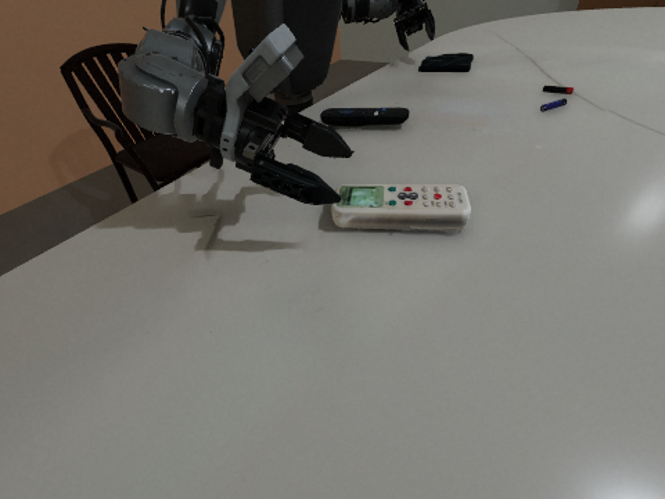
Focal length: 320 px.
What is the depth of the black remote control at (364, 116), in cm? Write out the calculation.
Physical size: about 13.7 cm
Opposite edges: (320, 118), (408, 116)
Apparent size = sqrt((408 - 320)^2 + (118 - 116)^2) = 88 px
Distance from the camera = focal length * physical size / apparent size = 320 * 13.7 / 88 = 49.8 cm
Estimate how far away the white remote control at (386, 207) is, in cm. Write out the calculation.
Physical size: about 13.0 cm
Opposite edges: (331, 207), (470, 207)
Apparent size = 470 - 331 = 139 px
Distance from the camera = focal length * physical size / apparent size = 320 * 13.0 / 139 = 29.9 cm
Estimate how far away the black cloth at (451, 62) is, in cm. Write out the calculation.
Physical size: about 10.7 cm
Opposite edges: (421, 62), (472, 62)
Apparent size = 472 - 421 = 51 px
Distance from the camera = focal length * physical size / apparent size = 320 * 10.7 / 51 = 67.1 cm
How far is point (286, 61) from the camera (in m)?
0.23
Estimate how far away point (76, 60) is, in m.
1.29
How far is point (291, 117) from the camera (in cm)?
32.5
